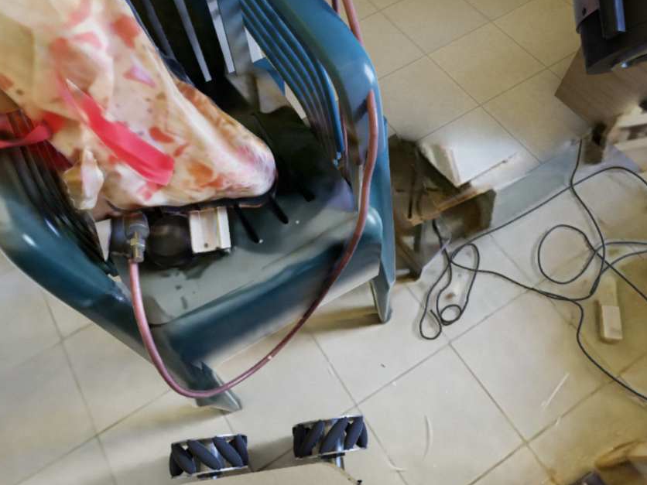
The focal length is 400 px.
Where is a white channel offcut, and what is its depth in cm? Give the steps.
Location: (215, 225)
Endpoints: (189, 232), (228, 227)
Apparent size = √((228 − 189)² + (232 − 227)²) = 39 px
Physical size ≈ 6.3 cm
Distance from the camera = focal length × physical size ÷ apparent size = 400 × 6.3 ÷ 39 = 64.6 cm
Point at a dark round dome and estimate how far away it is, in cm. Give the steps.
Location: (172, 251)
Endpoints: (159, 265), (163, 216)
Apparent size = √((163 − 159)² + (265 − 216)²) = 49 px
Physical size ≈ 7.8 cm
Distance from the camera = focal length × physical size ÷ apparent size = 400 × 7.8 ÷ 49 = 63.7 cm
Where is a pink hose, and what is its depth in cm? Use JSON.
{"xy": [207, 394], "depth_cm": 74.0}
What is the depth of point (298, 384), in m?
1.156
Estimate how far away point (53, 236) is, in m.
0.488
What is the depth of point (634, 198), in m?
1.327
